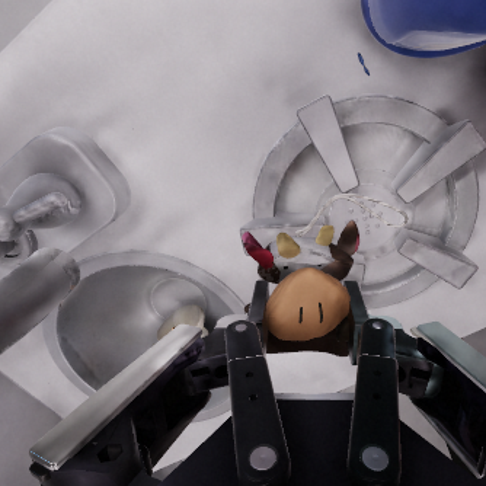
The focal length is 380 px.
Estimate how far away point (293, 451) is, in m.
0.093
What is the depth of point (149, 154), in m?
0.218
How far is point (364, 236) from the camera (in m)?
0.224
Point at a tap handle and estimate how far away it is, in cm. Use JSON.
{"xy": [8, 223], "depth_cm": 16.9}
